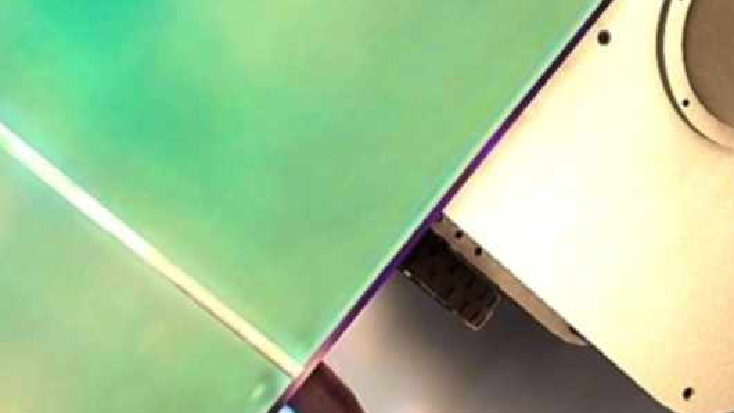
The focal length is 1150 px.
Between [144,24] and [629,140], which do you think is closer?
[144,24]

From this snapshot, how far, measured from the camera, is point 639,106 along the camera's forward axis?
37.17 inches

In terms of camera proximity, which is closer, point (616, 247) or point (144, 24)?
point (144, 24)

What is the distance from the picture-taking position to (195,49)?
33.5 cm

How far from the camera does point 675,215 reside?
97.5cm

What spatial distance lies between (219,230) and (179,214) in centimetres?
1.3

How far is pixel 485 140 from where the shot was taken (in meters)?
0.37

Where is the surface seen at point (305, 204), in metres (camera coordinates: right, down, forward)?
(-0.019, -0.001, 0.354)

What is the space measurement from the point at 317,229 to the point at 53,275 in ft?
0.26

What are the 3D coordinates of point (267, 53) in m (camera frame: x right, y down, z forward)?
(-0.029, -0.046, 0.342)

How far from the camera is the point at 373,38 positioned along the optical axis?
35.0 cm

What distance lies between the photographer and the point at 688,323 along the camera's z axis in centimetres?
99.9

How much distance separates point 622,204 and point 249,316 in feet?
2.14

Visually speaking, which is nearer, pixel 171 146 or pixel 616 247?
pixel 171 146

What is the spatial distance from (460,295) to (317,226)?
76.4cm

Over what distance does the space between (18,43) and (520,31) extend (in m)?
0.15

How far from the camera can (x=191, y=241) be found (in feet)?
1.14

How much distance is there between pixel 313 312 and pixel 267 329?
0.01 metres

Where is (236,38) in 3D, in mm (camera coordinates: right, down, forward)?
(-38, -50, 338)

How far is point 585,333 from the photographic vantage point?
969mm

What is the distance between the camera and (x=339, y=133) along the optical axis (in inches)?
13.91
